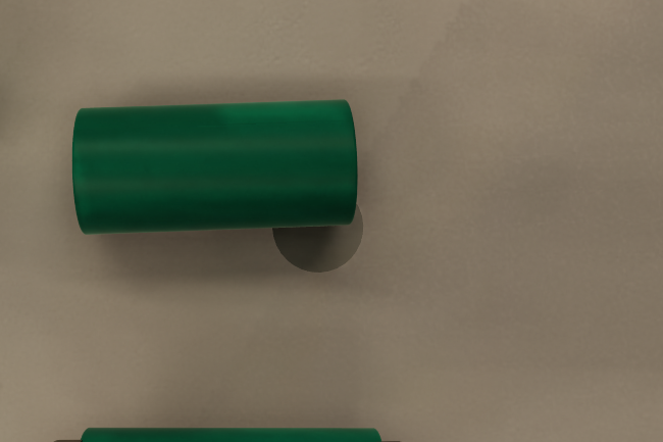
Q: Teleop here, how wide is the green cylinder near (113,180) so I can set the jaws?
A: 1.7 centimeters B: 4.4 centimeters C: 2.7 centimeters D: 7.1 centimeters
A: C
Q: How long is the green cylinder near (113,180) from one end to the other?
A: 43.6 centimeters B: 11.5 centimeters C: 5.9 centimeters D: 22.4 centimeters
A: C
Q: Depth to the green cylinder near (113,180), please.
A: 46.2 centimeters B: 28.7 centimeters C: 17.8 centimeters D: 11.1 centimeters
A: C
